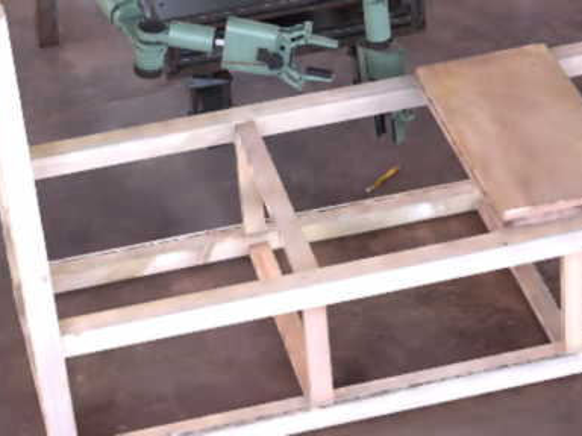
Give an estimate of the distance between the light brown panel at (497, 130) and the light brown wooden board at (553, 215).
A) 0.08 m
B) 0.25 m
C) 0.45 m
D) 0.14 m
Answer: B
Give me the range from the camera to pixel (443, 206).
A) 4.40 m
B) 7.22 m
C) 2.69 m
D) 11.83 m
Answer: A
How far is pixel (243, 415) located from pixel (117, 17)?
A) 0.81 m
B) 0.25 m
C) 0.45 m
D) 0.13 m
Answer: A
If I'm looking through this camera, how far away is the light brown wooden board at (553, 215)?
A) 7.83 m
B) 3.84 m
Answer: B
